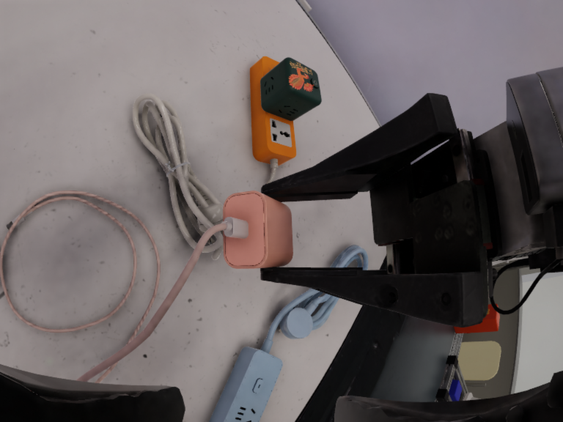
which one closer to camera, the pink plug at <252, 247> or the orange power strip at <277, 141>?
The pink plug is closer to the camera.

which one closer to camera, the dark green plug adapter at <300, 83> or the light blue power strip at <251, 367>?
The light blue power strip is closer to the camera.

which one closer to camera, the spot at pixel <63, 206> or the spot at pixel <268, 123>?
The spot at pixel <63, 206> is closer to the camera.

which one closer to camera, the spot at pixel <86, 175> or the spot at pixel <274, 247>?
The spot at pixel <274, 247> is closer to the camera.

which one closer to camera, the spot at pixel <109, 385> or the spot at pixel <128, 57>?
The spot at pixel <109, 385> is closer to the camera.

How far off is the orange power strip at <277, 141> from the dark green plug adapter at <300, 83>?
Just about 0.078 m.

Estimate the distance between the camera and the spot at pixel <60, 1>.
I'd say 0.215 m.

